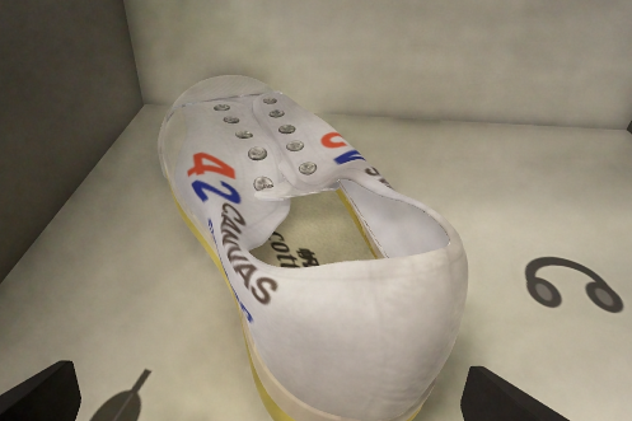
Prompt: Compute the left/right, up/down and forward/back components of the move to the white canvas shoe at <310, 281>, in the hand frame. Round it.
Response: right by 0.01 m, up by 0.02 m, forward by 0.02 m

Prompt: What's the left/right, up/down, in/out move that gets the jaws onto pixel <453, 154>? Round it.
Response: right by 0.12 m, up by 0.00 m, forward by 0.20 m

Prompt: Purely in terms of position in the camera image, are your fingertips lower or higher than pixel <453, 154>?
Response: lower

